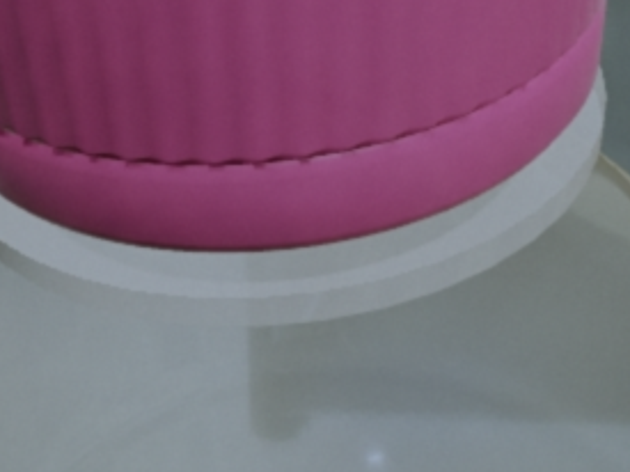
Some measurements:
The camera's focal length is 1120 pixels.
Query: If I'm looking through this camera, how far away is the surface at (255, 37)? Use inches. Answer in a sentence.
Result: Measured from the camera, the surface at (255, 37) is 1.5 in away.
Query: Can you tell how far the surface at (85, 42) is from the camera? Use inches. Answer in a sentence.
Result: The depth at the surface at (85, 42) is 1.5 in.
Query: What is the direct line distance between the surface at (264, 92) and the surface at (422, 159)? Use inches. Answer in a sentence.
Result: The estimated distance from the surface at (422, 159) to the surface at (264, 92) is 0.3 in.
Query: Estimate the camera's range to the surface at (260, 248). Use inches. Answer in a sentence.
Result: In this image, the depth of the surface at (260, 248) is roughly 1.7 in.
Query: Estimate depth: the surface at (422, 159). Use inches. Answer in a sentence.
Result: The surface at (422, 159) is at a depth of 1.6 in.
